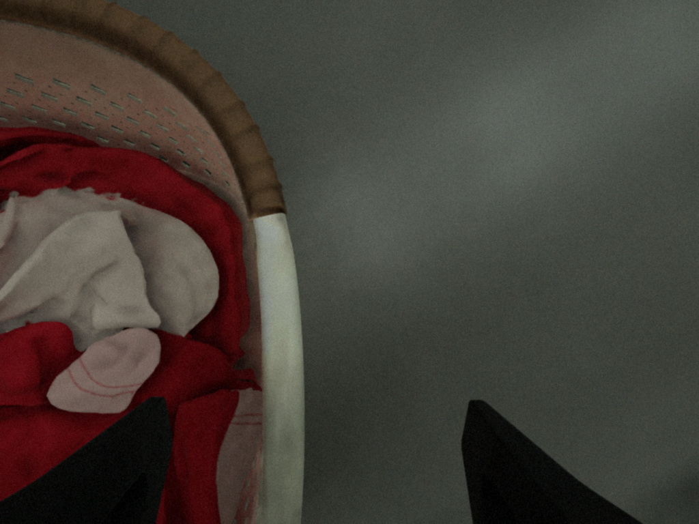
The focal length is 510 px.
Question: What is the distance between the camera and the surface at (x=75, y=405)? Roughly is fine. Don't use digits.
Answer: nineteen centimetres

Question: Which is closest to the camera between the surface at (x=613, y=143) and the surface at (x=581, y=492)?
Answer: the surface at (x=581, y=492)

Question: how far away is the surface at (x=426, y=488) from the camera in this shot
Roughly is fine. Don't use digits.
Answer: twenty-nine centimetres

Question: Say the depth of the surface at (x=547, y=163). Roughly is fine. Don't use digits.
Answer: twenty-nine centimetres

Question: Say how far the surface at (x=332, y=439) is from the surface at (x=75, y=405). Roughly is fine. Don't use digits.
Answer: fourteen centimetres

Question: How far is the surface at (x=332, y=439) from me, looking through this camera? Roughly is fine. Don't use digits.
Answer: twenty-nine centimetres

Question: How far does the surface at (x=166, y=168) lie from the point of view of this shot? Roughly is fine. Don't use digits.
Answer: twenty-four centimetres

